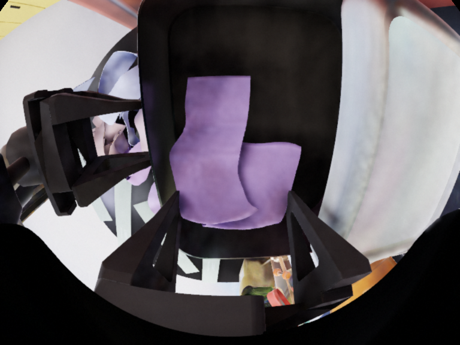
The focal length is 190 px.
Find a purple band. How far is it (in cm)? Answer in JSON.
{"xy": [218, 176], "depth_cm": 13.4}
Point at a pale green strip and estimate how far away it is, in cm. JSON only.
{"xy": [102, 209], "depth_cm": 46.4}
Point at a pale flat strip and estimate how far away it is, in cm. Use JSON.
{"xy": [209, 269], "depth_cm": 54.8}
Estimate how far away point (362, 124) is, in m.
0.08
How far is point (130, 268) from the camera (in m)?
0.07
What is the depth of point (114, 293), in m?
0.06
